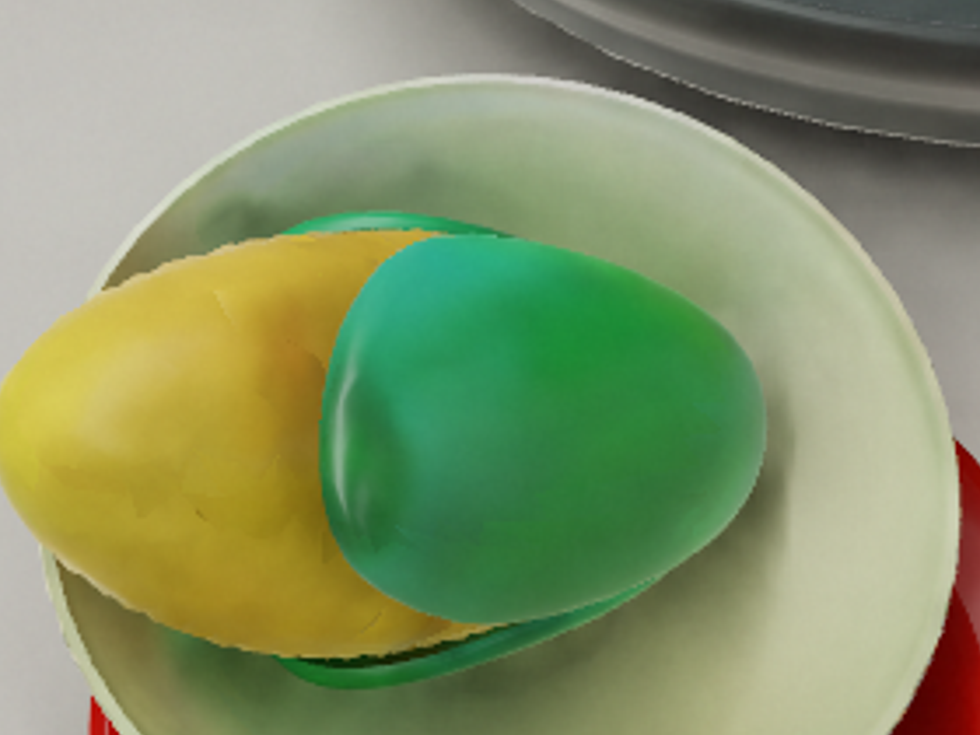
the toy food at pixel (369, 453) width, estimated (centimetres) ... 4.3
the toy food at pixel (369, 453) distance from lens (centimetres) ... 9.5
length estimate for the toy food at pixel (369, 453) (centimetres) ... 6.3
